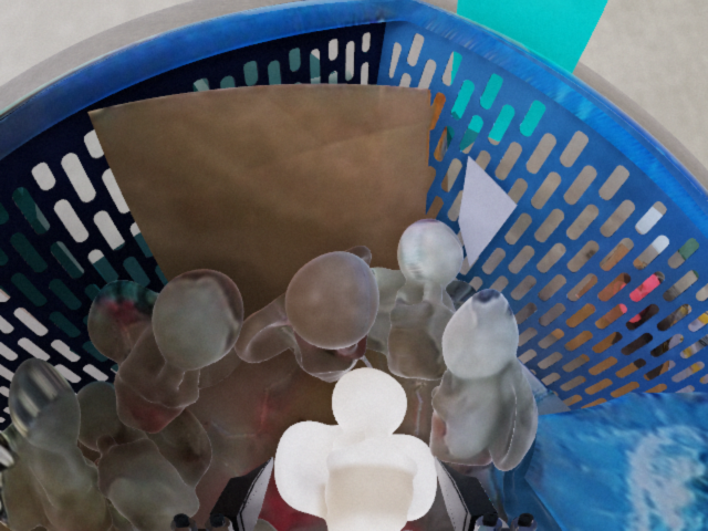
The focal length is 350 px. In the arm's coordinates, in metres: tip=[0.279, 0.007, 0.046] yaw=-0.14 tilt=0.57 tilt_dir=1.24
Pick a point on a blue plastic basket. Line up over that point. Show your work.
Blue plastic basket: at (343, 188)
Spot straight below the gripper: (347, 459)
Gap right in the picture ~ -0.013 m
Gap up in the picture ~ 0.136 m
Picture right, in the arm's axes = (cos(yaw), sin(yaw)) = (cos(-0.14), sin(-0.14)) = (0.990, -0.140)
Picture up, in the arm's axes = (-sin(yaw), cos(yaw)) = (0.140, 0.990)
Move = gap right * picture right + gap up * picture up = -0.013 * (0.990, -0.140) + 0.136 * (0.140, 0.990) = (0.006, 0.136) m
Target = tip + move = (0.279, 0.007) + (0.006, 0.136) = (0.285, 0.143) m
Distance to move = sqrt(0.006**2 + 0.136**2) = 0.136 m
Lined up before the move (within 0.02 m)? 0.136 >= 0.02, so no
